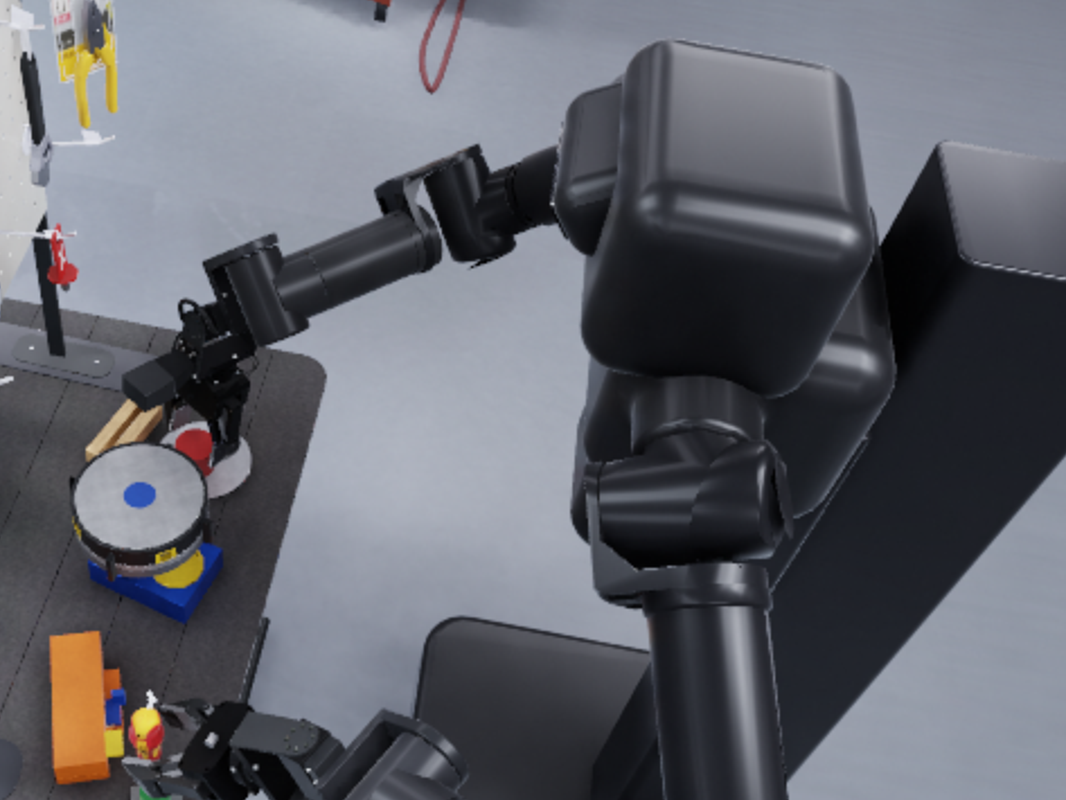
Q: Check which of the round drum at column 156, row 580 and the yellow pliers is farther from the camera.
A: The round drum
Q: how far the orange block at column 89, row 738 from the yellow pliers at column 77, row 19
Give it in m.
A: Around 0.7 m
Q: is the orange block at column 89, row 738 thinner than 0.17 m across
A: Yes
